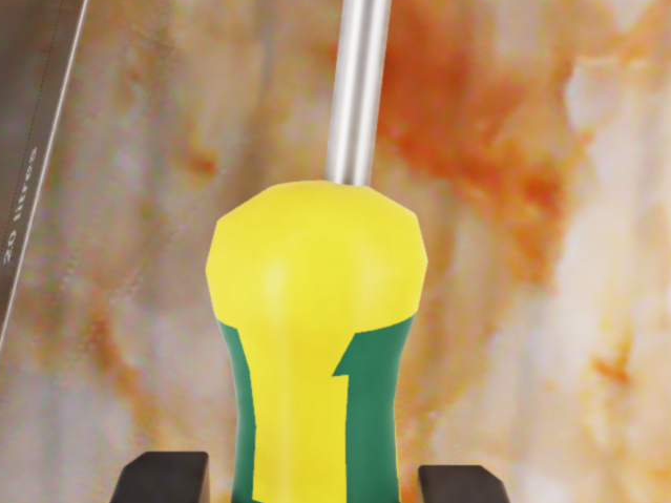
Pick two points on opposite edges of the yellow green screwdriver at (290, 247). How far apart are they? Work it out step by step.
True size ≈ 2.5 cm
Edge pixels: (211, 247), (423, 247)
Size in the image = 423 - 211 = 212 px
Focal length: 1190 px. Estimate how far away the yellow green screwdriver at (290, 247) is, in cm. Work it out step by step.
Depth = focal length × true size / size in the image = 1190 × 2.5 / 212 = 14.0 cm
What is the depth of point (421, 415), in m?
0.503
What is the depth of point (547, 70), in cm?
47.0
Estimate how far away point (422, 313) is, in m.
0.493
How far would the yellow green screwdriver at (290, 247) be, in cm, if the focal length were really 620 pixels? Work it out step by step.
Depth = focal length × true size / size in the image = 620 × 2.5 / 212 = 7.3 cm
